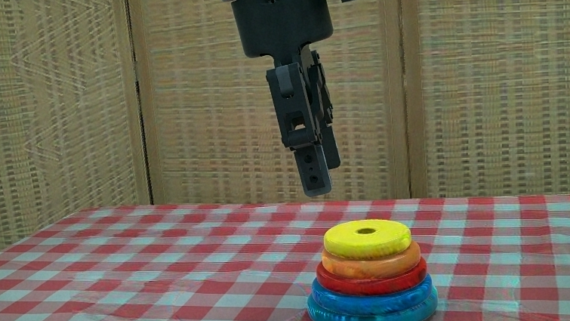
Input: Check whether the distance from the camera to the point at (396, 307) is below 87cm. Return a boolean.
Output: true
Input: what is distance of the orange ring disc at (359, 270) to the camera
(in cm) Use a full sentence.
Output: By my estimate, the orange ring disc at (359, 270) is 64.7cm from the camera.
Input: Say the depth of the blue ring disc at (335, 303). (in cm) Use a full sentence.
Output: The blue ring disc at (335, 303) lies at roughly 65.3cm from the camera.
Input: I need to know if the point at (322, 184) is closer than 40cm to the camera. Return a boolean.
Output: false
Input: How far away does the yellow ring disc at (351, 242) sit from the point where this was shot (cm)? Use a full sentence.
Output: The depth of the yellow ring disc at (351, 242) is 65.9cm.
